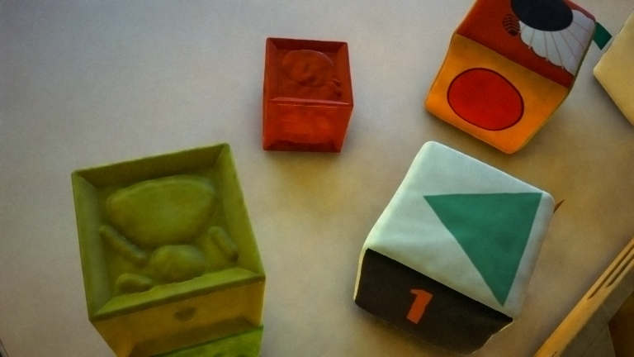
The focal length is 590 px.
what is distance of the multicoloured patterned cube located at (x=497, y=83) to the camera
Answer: 376 millimeters.
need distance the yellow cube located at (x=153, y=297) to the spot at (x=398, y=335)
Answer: 203 millimeters.
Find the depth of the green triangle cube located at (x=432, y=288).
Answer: 288 millimeters.
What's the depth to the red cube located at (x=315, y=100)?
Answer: 365 millimeters.
